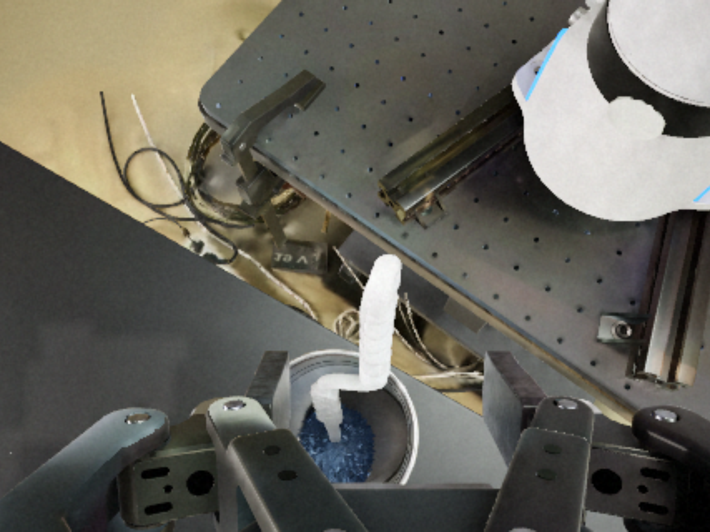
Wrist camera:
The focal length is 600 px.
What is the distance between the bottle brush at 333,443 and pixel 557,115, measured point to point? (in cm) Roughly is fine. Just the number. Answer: 28
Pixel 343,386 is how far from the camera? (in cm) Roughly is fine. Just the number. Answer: 31
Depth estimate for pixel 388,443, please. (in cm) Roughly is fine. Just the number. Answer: 51
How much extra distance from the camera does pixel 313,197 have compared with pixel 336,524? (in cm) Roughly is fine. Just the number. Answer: 48
